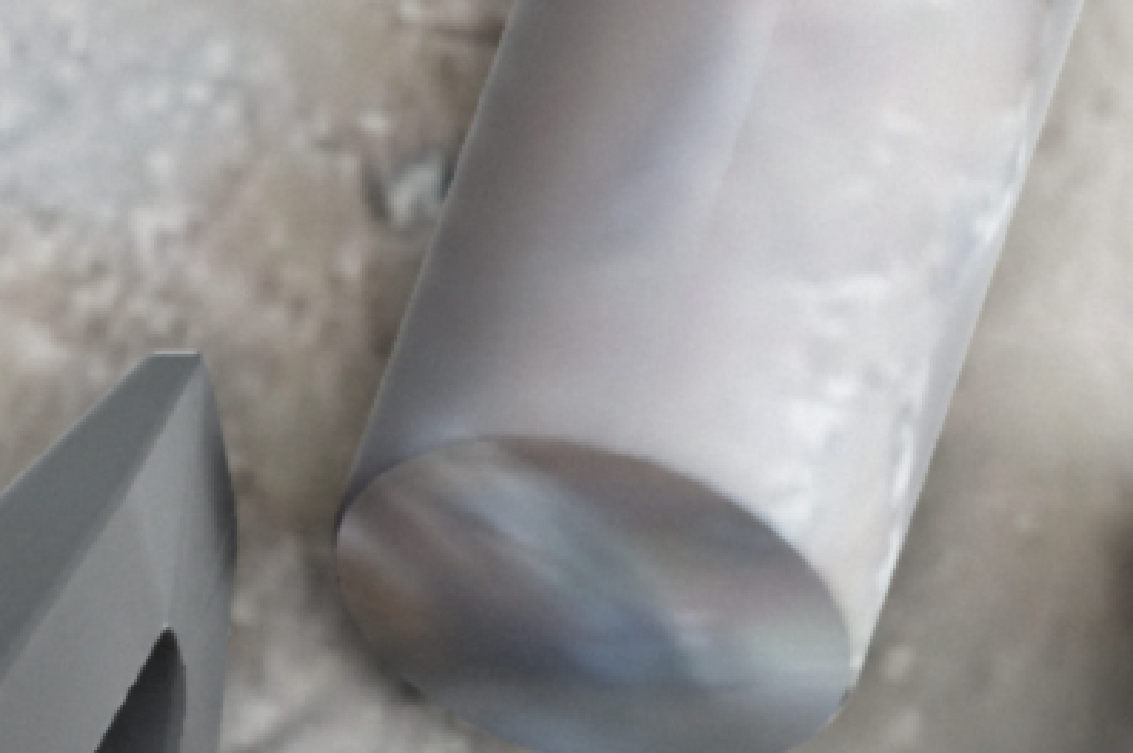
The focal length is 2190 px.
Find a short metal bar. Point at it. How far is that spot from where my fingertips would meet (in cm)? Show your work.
Where the fingertips would meet: pixel (703, 434), depth ~ 12.0 cm
Short metal bar: pixel (746, 206), depth ~ 10.1 cm
Forward = object depth - fingertip depth = 10.1 - 12.0 = -1.9 cm
Right of the fingertips ~ 0.2 cm
Down from the fingertips ~ -1.1 cm
Straight-line distance = sqrt(forward**2 + right**2 + down**2) = sqrt((-1.9)**2 + 0.2**2 + (-1.1)**2) = 2.2 cm
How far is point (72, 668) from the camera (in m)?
0.09
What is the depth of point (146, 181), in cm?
12.8
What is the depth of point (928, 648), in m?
0.12
